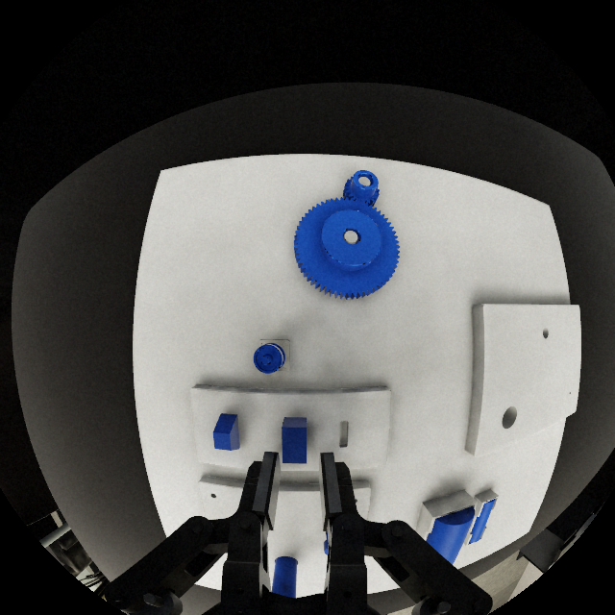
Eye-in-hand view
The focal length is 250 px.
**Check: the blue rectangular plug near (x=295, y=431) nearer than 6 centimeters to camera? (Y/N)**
N

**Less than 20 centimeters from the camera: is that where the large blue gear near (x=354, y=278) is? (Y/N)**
Y

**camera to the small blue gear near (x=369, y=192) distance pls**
13.2 centimeters

